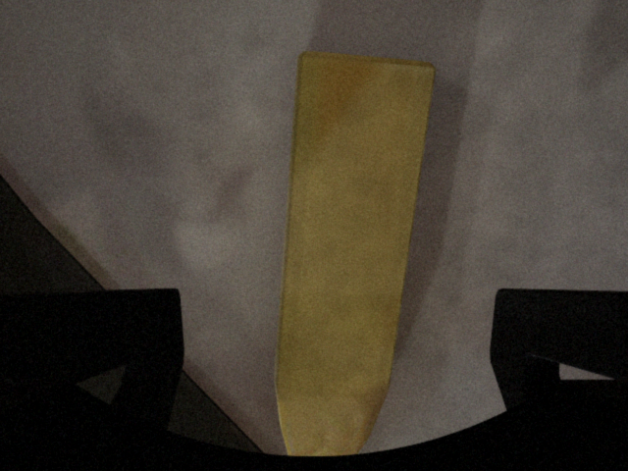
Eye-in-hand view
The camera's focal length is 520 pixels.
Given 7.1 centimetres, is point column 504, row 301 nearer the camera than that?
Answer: No
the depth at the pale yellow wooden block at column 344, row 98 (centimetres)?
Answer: 9.9 centimetres
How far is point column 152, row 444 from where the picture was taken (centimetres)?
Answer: 1.6 centimetres
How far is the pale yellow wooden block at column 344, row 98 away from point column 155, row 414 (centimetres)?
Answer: 6.4 centimetres
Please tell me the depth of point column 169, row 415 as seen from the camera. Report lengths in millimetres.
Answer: 88 millimetres
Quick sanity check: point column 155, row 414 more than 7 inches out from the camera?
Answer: No
